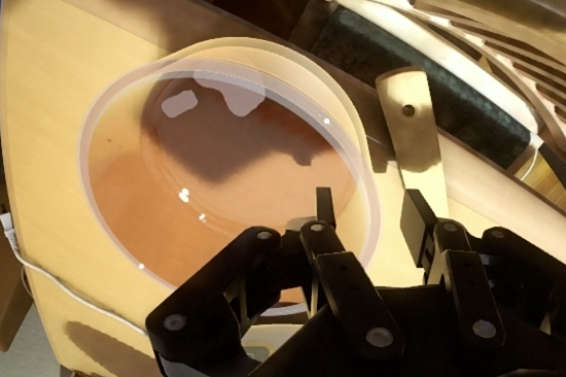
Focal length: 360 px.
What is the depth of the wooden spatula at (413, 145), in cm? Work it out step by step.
Actual size ≈ 2.5 cm
Edges: (394, 149), (438, 140)
Apparent size = √((438 − 394)² + (149 − 140)²) = 45 px
Distance from the camera = focal length × actual size ÷ apparent size = 360 × 2.5 ÷ 45 = 20.0 cm
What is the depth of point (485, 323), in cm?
7.2
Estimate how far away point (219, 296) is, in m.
0.09
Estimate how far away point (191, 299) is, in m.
0.08
